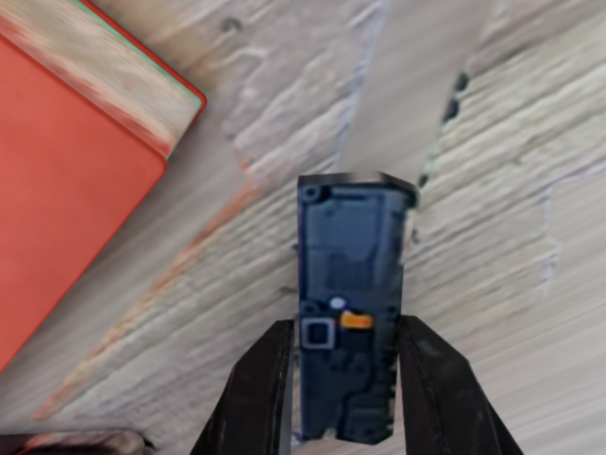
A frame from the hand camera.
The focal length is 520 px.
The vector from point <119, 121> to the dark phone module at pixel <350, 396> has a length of 7.1 centimeters.
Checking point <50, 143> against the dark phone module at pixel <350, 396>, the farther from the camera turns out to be the dark phone module at pixel <350, 396>.
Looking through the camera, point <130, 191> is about 9.2 centimeters away.
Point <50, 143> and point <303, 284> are 4.9 centimeters apart.
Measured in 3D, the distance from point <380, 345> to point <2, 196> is 7.5 centimeters.
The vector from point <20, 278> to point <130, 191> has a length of 3.1 centimeters.
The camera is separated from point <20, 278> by 10.3 centimeters.
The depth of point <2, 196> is 9.3 centimeters.
